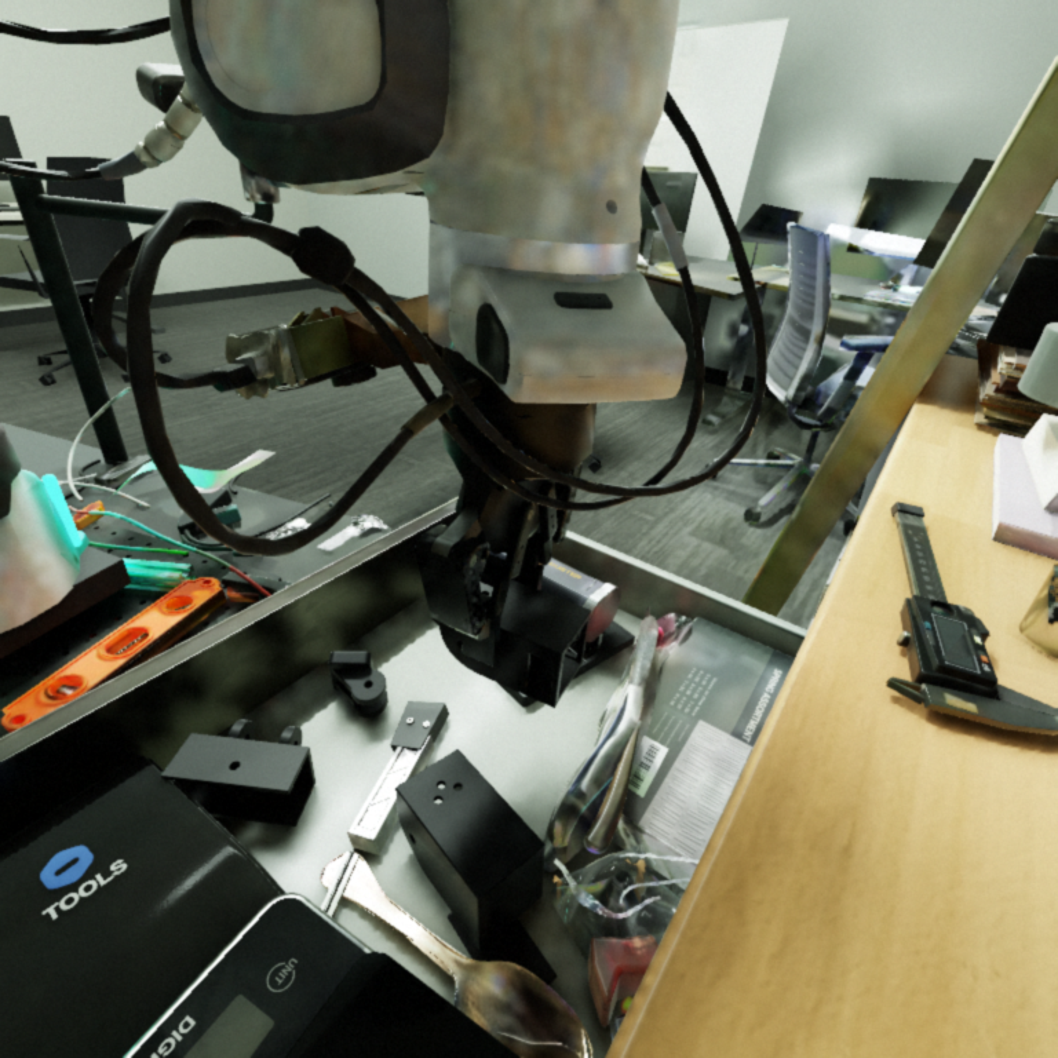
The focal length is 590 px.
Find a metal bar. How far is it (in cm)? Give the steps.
Position in the image: (423, 715)
Edge pixels: (363, 849), (431, 702)
Apparent span = √((431 − 363)² + (849 − 702)²) = 162 px
True span ≈ 10.5 cm
Distance = focal length × true span ÷ apparent span = 590 × 10.5 ÷ 162 = 38.2 cm
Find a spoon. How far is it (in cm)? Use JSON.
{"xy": [493, 987], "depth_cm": 29.0}
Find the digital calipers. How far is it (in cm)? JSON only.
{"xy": [951, 677], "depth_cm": 27.0}
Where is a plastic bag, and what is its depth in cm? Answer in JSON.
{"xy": [588, 794], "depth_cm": 34.1}
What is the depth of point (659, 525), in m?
2.267
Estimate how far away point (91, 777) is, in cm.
34.6
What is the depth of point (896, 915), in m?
0.192
